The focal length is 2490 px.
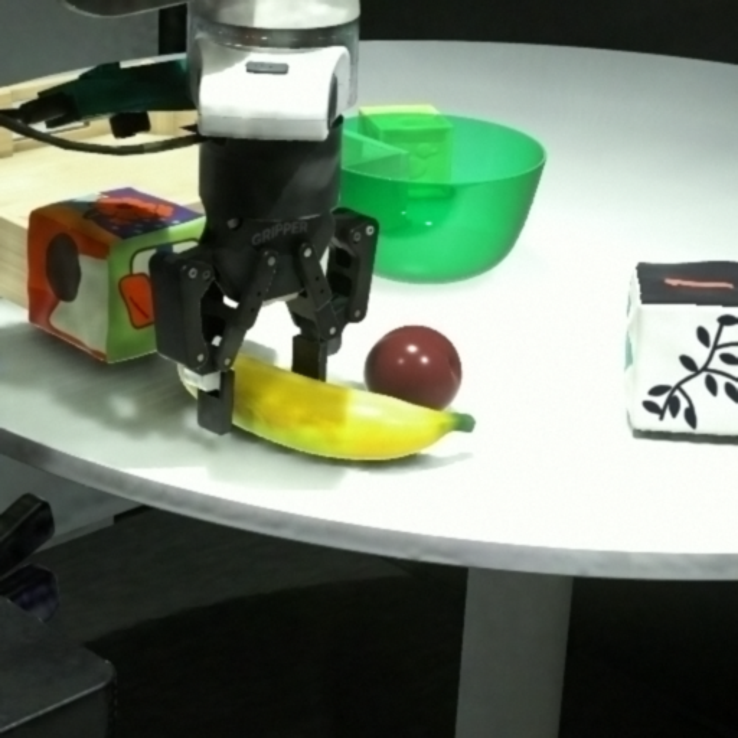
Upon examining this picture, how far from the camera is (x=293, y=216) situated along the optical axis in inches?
50.09

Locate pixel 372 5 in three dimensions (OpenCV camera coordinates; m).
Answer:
(0.004, -0.387, 2.652)

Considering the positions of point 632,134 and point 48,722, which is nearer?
point 48,722

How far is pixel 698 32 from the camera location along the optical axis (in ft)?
7.674

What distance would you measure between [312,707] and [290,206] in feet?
4.380

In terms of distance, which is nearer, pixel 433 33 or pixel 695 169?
pixel 695 169

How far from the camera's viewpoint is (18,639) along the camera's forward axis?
1.101 m

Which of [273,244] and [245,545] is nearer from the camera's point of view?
[273,244]

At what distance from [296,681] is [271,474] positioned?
130.9 cm

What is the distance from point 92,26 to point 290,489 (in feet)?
4.759

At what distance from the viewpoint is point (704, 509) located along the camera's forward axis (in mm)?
1288

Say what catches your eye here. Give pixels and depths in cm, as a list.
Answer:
- yellow banana [333,430]: 130.3 cm

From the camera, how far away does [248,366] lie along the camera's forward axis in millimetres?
1343

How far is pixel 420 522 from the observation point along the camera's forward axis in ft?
4.122

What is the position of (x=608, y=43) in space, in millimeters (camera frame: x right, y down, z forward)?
(233, -316, 2423)

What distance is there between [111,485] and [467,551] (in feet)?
0.642

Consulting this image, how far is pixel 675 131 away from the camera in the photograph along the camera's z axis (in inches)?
76.14

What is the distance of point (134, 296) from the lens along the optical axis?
4.646 ft
